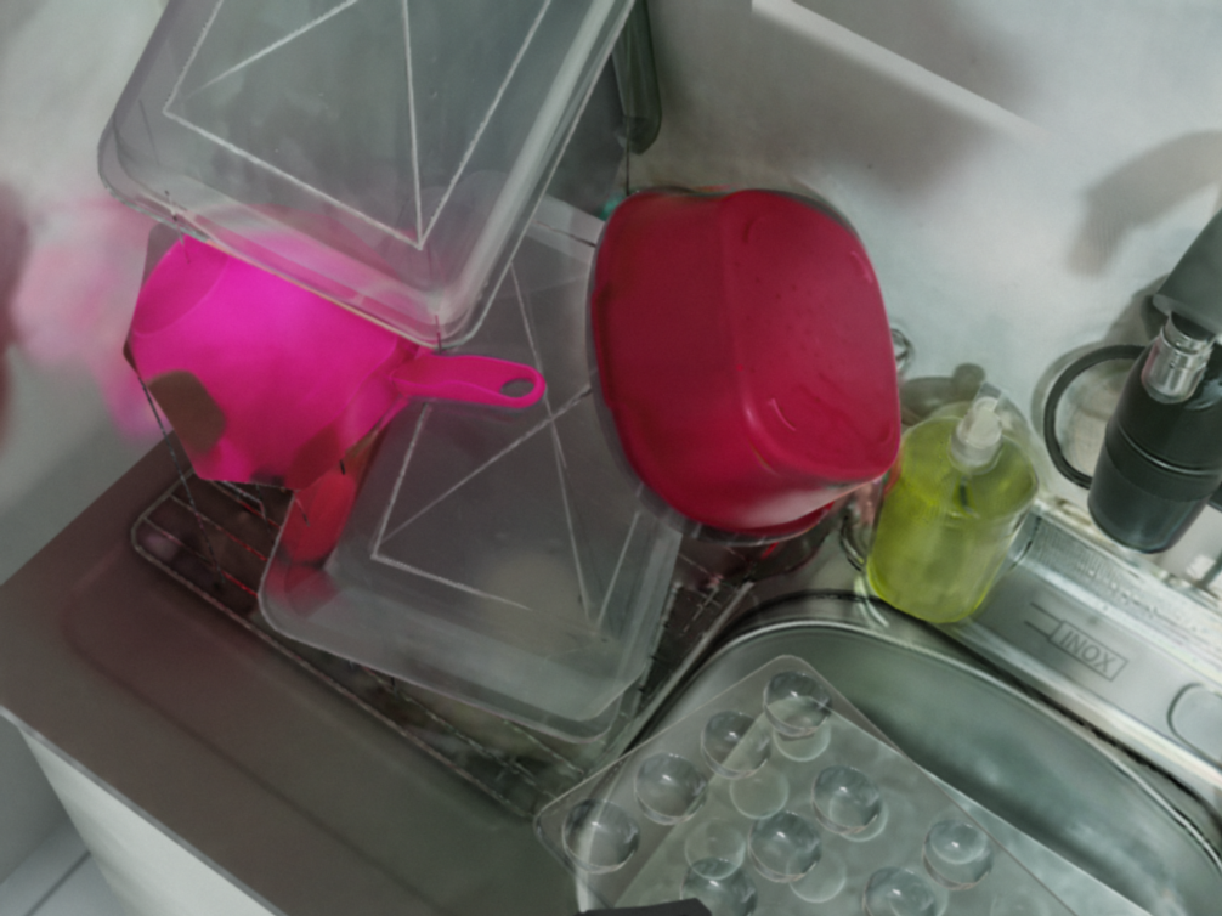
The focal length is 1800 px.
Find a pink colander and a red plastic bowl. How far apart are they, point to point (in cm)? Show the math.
Pink colander: at (236, 384), depth ≈ 98.2 cm
Red plastic bowl: at (748, 394), depth ≈ 102.1 cm
Difference across the image ≈ 27.8 cm
Depth difference = 102.1 − 98.2 = 3.9 cm
Straight-line distance = √(difference across the image² + depth difference²) = √(27.8² + 3.9²) = 28.1 cm
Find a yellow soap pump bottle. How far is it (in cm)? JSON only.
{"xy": [967, 530], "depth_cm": 119.2}
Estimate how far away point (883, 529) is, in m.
1.24
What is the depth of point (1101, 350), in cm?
109.7
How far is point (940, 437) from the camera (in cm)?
120.4
